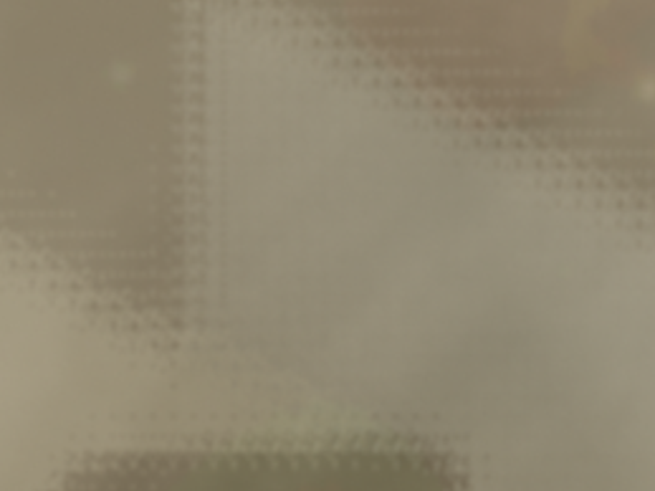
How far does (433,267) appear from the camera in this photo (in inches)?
4.27

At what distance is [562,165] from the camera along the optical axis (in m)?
0.110

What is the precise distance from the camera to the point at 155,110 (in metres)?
0.109

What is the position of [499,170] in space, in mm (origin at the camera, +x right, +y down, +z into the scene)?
(9, -4, 110)

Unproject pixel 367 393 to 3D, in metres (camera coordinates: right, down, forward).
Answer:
(0.002, 0.007, 0.107)

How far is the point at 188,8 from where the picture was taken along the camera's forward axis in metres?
0.110

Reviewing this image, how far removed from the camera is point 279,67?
0.110 m

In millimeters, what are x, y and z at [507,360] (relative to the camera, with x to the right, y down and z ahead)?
(9, 6, 108)

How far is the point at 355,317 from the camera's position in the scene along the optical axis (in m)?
0.108

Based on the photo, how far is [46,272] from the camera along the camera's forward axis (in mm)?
107

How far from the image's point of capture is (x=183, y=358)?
0.350 ft

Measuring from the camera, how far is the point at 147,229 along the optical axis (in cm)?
10.8
